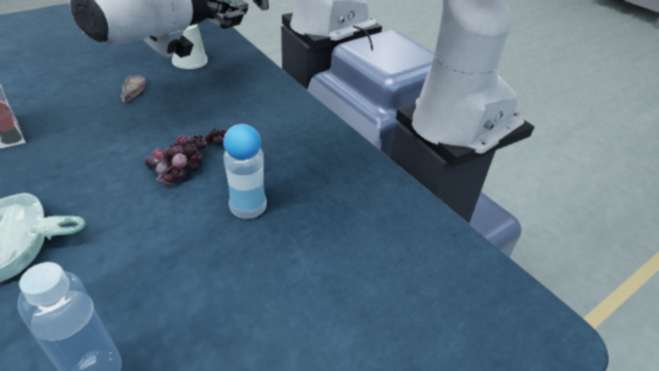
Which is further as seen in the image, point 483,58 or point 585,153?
point 585,153

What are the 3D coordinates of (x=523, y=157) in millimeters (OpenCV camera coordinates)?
(871, -127, 2119)

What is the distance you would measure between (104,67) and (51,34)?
0.23 m

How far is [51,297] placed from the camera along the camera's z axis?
410 mm

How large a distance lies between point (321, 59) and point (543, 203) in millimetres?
1189

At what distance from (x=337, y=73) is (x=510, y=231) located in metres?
0.68

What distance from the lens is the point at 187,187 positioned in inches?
30.12

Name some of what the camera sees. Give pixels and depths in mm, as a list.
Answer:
- correction tape (134, 81): 966 mm
- clear bottle (64, 332): 431 mm
- light green container (20, 240): 628 mm
- blue capped bottle (248, 187): 677 mm

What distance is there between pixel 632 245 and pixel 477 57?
1404mm

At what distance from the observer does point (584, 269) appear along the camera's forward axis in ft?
5.43

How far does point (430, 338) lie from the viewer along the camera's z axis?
0.59 metres

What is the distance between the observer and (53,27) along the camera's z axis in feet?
3.81

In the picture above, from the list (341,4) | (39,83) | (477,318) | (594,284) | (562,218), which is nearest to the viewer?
(477,318)

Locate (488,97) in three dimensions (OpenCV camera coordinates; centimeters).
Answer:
(27.4, -15.2, 81.3)

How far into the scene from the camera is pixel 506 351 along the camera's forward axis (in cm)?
57.8

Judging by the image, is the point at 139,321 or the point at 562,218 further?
the point at 562,218

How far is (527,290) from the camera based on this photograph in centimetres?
64.8

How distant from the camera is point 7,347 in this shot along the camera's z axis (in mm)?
548
